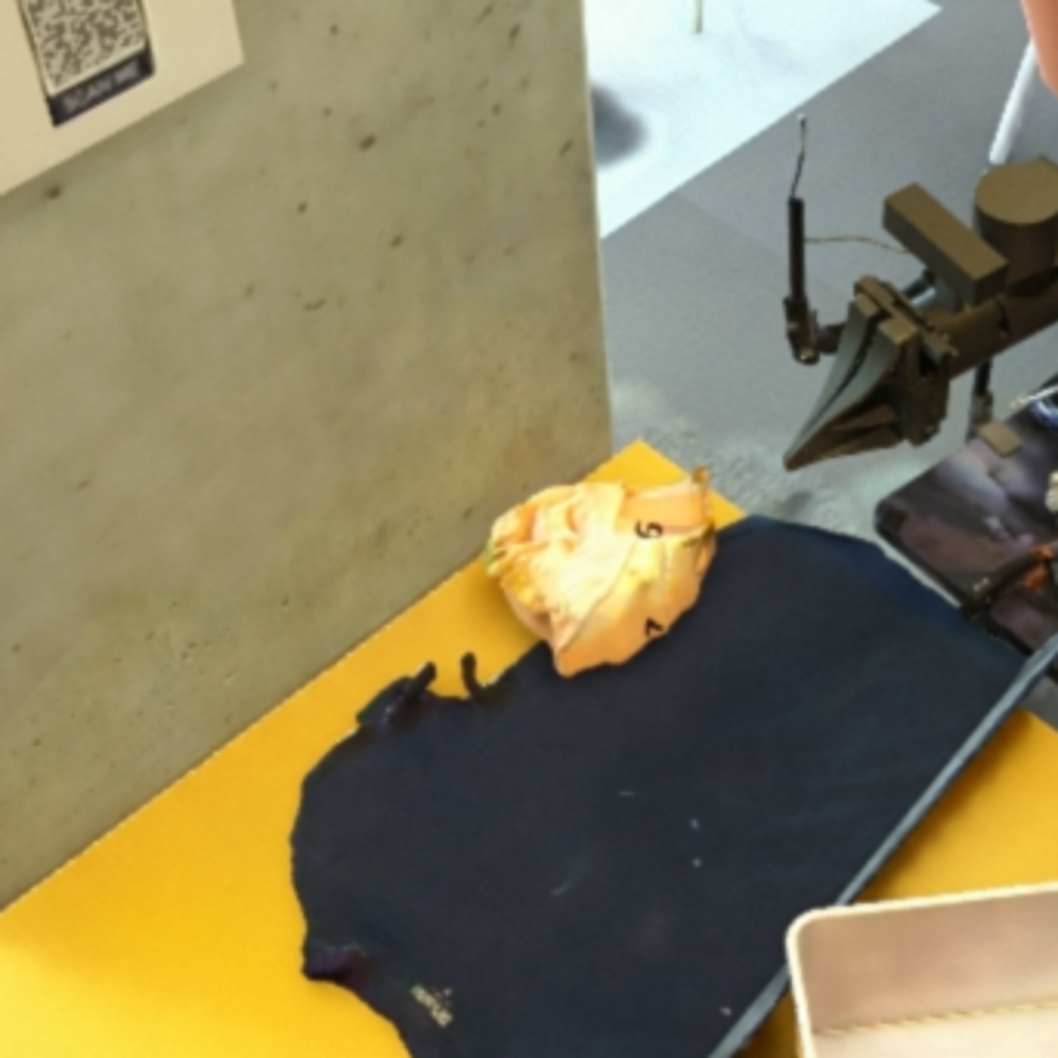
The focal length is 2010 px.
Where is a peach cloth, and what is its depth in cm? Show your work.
Location: (623, 561)
Endpoints: (504, 590), (711, 558)
Apparent span = sqrt((711 - 504)^2 + (590 - 558)^2) = 209 px
Real span: about 18.8 cm
Depth = focal length * real span / apparent span = 2010 * 18.8 / 209 = 180.8 cm
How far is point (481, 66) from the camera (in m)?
1.547
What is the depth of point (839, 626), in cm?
178.9
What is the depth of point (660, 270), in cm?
324.3
